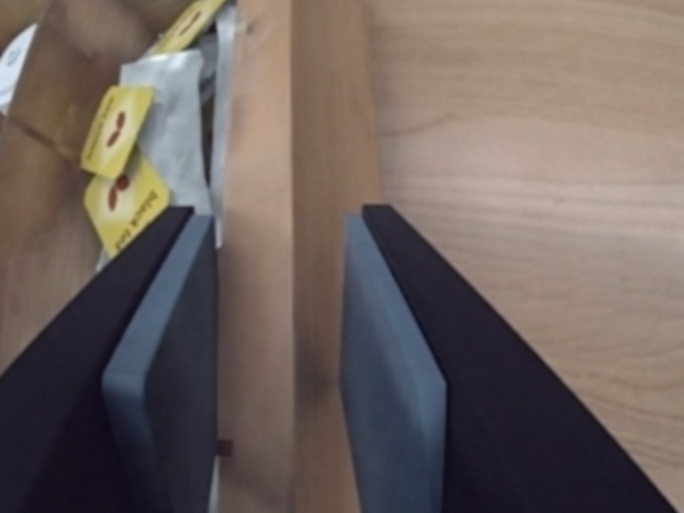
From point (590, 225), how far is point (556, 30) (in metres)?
0.071

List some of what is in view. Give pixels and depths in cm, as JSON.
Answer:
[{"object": "yellow tag", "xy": [112, 120], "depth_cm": 11.4}]

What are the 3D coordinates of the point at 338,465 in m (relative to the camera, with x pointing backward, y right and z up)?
(-0.074, 0.000, -0.034)

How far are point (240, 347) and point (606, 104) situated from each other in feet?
0.444

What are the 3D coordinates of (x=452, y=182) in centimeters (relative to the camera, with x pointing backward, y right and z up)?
(-14.2, 3.4, 2.2)

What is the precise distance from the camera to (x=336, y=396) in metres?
0.077

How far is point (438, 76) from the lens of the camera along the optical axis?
0.499 ft

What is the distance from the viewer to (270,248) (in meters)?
0.065

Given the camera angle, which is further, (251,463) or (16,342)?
(16,342)

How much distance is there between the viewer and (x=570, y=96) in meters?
0.137

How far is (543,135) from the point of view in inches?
5.39

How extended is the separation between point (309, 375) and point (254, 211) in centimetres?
2.5

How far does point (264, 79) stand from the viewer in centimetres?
7.4

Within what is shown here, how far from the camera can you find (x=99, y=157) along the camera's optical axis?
113 millimetres

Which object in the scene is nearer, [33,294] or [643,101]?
[33,294]

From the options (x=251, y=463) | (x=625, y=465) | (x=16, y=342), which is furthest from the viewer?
(x=16, y=342)

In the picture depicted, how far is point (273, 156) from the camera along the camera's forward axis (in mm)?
69

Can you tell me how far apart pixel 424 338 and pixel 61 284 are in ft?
0.361
